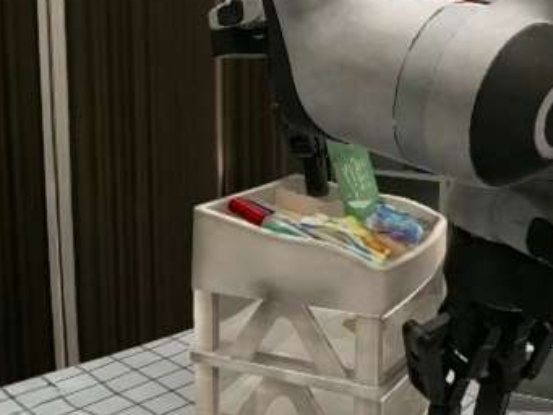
### From the yellow packet located at (359, 237), how far is the point at (206, 406)?
a) 7.0 inches b) 25.2 inches c) 47.6 inches d) 13.3 inches
a

### how far away is the point at (206, 406) from the camera in this shot
a) 2.3 inches b) 22.2 inches c) 4.9 inches d) 10.5 inches
b

### Going by depth from the camera, is the point at (409, 226) the nearer one relative to the point at (300, 86)?
a) No b) Yes
a

### What's the depth of the yellow packet located at (359, 237) in this frame?
a) 12.3 inches b) 21.8 inches
b

### Please determine how far apart the point at (166, 214) and the point at (409, 226) are.
a) 27.1 inches b) 50.5 inches c) 94.0 inches d) 14.6 inches
a

### How far is the point at (179, 316) from me, looking through this camera?
a) 48.7 inches b) 27.3 inches
a

### The point at (490, 281) is how far from the camera?
a) 192.2 inches b) 88.1 inches c) 18.5 inches d) 40.4 inches
c

